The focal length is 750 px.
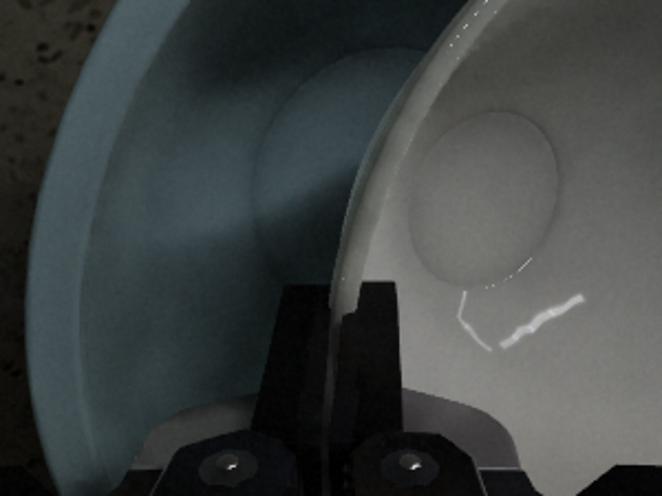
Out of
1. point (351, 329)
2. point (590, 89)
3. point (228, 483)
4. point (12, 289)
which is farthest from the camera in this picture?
point (12, 289)

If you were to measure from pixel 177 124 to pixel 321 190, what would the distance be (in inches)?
2.04

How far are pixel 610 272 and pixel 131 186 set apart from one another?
11.3 cm

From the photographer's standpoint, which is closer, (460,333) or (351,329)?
(351,329)

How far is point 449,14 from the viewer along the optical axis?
0.621 feet

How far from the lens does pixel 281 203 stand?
0.647 feet

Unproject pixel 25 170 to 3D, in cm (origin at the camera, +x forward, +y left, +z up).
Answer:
(17.5, 6.9, 1.7)

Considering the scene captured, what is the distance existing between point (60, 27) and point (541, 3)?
0.336 feet

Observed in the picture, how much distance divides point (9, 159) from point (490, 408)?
0.397 feet

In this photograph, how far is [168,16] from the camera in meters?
0.096

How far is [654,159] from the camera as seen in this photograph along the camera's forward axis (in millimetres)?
169

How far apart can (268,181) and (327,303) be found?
0.100m

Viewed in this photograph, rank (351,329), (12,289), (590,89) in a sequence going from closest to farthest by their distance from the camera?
(351,329)
(590,89)
(12,289)

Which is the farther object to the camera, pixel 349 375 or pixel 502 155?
pixel 502 155

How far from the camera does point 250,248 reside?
19.5 cm

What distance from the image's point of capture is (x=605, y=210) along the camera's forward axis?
177mm

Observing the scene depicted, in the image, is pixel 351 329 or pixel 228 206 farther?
pixel 228 206

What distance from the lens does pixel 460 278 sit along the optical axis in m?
0.174

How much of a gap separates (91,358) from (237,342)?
0.076m

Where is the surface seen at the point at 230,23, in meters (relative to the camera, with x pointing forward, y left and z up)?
(0.153, 0.020, 0.045)

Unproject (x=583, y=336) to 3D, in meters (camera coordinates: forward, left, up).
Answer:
(0.177, -0.061, -0.021)

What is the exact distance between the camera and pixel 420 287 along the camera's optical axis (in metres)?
0.166

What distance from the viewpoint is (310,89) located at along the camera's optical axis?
0.622 feet
